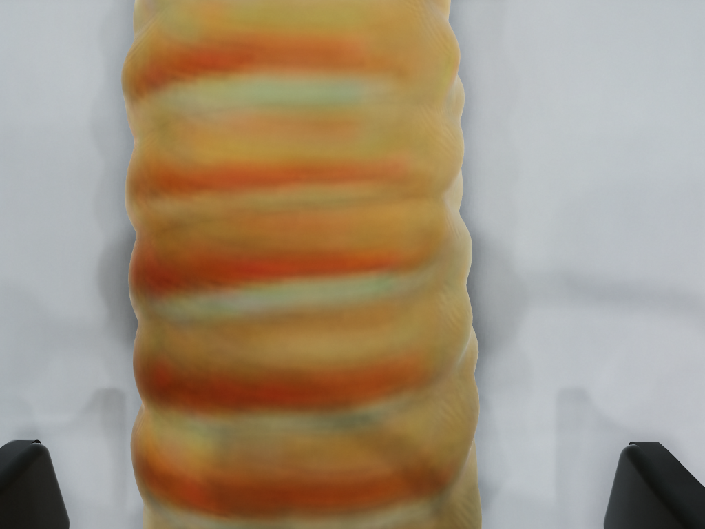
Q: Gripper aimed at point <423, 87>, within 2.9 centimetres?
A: No.
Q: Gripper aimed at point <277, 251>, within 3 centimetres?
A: No.
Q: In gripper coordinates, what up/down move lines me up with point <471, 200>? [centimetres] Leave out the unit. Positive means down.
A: -3.5
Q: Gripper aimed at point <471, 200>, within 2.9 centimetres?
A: No.
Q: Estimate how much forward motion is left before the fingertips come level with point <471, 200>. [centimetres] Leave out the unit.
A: 4.8
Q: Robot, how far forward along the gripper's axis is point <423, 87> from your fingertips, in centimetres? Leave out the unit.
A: 2.3
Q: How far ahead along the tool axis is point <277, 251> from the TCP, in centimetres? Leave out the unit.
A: 0.6
